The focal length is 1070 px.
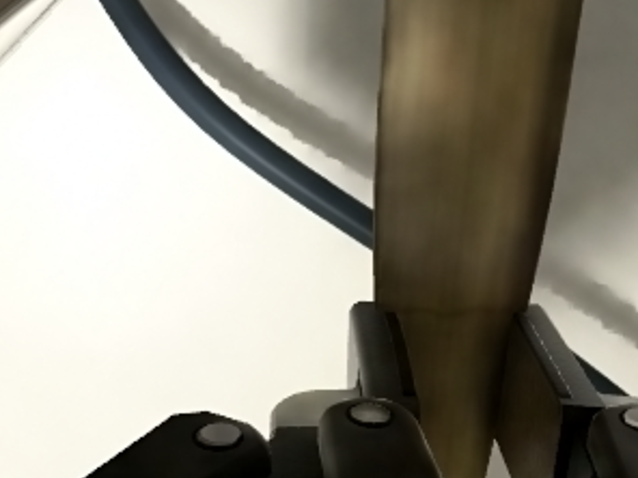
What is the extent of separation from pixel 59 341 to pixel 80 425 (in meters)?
0.025

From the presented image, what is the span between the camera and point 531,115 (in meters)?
0.153

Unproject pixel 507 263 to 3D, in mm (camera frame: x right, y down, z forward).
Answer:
(28, 4, 160)

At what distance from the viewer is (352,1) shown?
0.861 ft

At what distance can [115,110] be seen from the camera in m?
0.268

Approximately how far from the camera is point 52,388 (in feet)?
0.948

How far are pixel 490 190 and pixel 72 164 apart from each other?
144 mm

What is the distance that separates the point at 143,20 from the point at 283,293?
8.1 cm

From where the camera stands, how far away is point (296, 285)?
0.283 m

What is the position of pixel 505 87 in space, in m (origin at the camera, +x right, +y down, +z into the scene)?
(0.026, -0.021, 0.152)

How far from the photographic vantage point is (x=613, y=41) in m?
0.268

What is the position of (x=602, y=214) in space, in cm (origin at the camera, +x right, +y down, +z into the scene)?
(7.3, -0.6, 28.1)

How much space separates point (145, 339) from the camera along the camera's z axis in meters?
0.286

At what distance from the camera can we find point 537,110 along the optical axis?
15.3cm

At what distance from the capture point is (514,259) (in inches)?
6.30

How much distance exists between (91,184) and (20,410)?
0.222 ft
